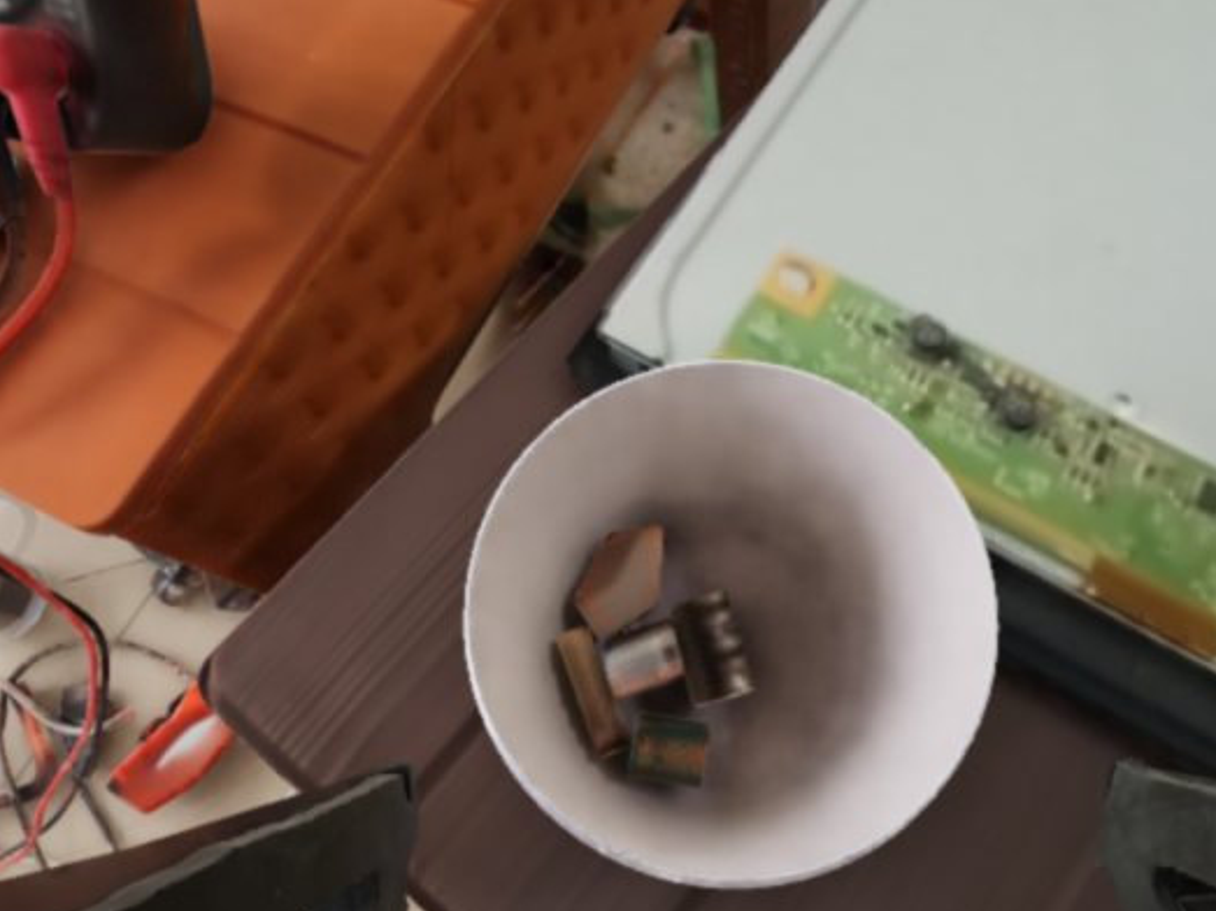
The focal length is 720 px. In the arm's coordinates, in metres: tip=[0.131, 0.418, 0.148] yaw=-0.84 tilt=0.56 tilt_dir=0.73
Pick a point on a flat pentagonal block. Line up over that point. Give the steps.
Flat pentagonal block: pixel (628, 554)
Going straight down, the gripper lands at: (723, 789)
Error right in the image ≈ -0.020 m
Error up in the image ≈ 0.047 m
Image right, in the arm's axes = (cos(yaw), sin(yaw)) = (cos(-0.84), sin(-0.84)) = (0.667, -0.745)
Image up, in the arm's axes = (-sin(yaw), cos(yaw)) = (0.745, 0.667)
Move = error right × image right + error up × image up = -0.020 × (0.667, -0.745) + 0.047 × (0.745, 0.667) = (0.022, 0.046) m
New position = tip + move = (0.131, 0.418) + (0.022, 0.046) = (0.153, 0.464) m
Distance to move = √(0.022² + 0.046²) = 0.051 m
Lined up before moving (within 0.02 m)? 0.051 ≥ 0.02, so no
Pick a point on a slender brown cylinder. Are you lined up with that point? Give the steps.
Slender brown cylinder: pixel (603, 719)
Going straight down, the gripper lands at: (723, 789)
Error right in the image ≈ -0.024 m
Error up in the image ≈ 0.014 m
Image right, in the arm's axes = (cos(yaw), sin(yaw)) = (cos(-0.84), sin(-0.84)) = (0.667, -0.745)
Image up, in the arm's axes = (-sin(yaw), cos(yaw)) = (0.745, 0.667)
Move = error right × image right + error up × image up = -0.024 × (0.667, -0.745) + 0.014 × (0.745, 0.667) = (-0.006, 0.027) m
New position = tip + move = (0.131, 0.418) + (-0.006, 0.027) = (0.125, 0.445) m
Distance to move = √((-0.006)² + 0.027²) = 0.028 m
Lined up (within 0.02 m)? 0.028 ≥ 0.02, so no
